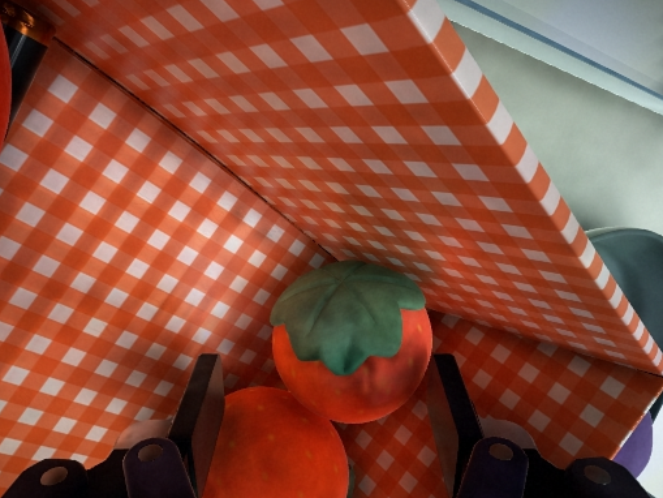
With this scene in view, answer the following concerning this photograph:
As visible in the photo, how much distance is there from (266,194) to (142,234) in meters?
0.037

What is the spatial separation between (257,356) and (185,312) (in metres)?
0.035

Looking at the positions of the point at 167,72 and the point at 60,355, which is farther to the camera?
the point at 60,355

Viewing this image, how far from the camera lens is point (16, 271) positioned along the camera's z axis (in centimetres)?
13.6

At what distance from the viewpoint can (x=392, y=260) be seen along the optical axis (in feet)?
0.528

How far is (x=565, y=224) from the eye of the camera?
9.4 centimetres

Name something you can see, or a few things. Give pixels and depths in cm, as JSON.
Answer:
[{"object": "red fruit", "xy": [327, 351], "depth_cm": 15.0}]

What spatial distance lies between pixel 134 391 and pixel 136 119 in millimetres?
86

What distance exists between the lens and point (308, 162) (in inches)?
4.70

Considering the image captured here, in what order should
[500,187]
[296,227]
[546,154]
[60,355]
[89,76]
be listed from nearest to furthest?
[500,187] → [89,76] → [60,355] → [296,227] → [546,154]

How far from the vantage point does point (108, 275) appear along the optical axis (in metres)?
0.149

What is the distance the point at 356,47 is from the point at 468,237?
2.35 inches

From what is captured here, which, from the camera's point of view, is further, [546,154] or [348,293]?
[546,154]

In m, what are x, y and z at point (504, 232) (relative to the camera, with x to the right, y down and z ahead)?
(0.035, -0.003, 0.106)

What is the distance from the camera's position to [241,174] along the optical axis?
0.497 ft

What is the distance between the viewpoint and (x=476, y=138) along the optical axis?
7.8cm

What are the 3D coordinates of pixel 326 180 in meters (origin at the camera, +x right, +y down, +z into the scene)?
(-0.001, -0.016, 0.125)

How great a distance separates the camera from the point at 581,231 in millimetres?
99
